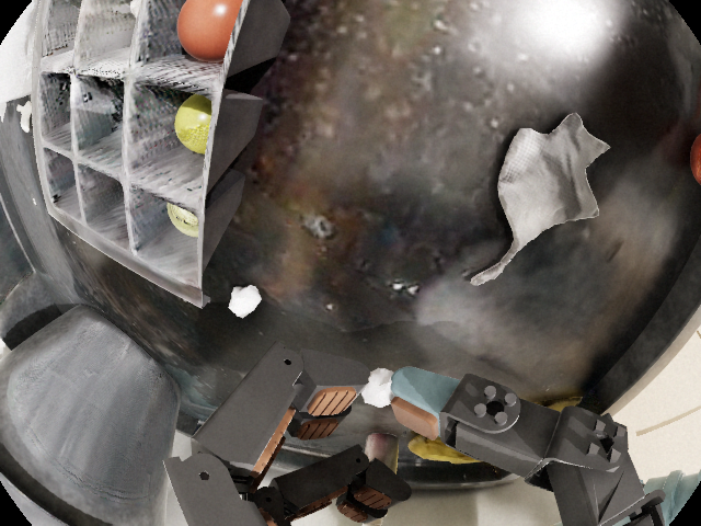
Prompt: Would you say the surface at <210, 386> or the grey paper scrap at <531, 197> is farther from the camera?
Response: My answer is the surface at <210, 386>.

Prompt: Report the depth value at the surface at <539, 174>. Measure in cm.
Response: Depth: 7.1 centimetres.

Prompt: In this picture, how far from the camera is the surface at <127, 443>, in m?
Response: About 0.133 metres.

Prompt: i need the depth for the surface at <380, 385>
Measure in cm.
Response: Roughly 9.5 centimetres from the viewpoint.

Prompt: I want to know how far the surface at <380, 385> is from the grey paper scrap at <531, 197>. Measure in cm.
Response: Somewhere around 8.2 centimetres.

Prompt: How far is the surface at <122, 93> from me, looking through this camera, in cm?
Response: About 5.6 centimetres.

